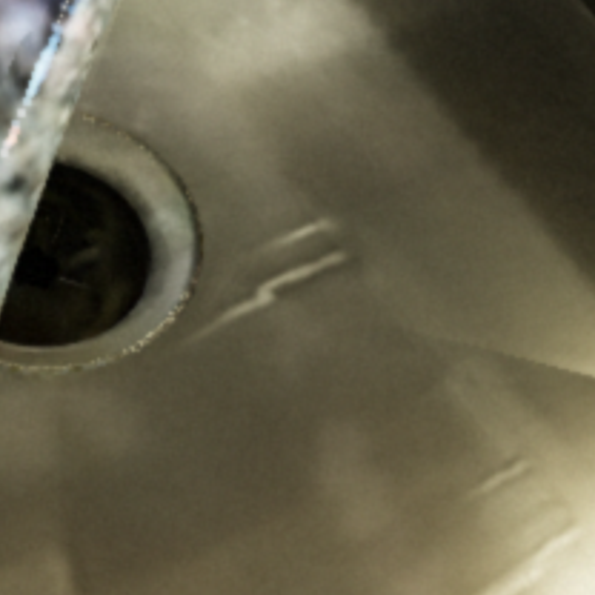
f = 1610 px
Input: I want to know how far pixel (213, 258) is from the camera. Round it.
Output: I'd estimate 61 cm.
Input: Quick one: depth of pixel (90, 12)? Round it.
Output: Close to 15 cm.
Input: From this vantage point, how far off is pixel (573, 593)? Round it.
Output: Approximately 56 cm.
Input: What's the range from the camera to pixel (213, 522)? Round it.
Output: Estimated at 55 cm.
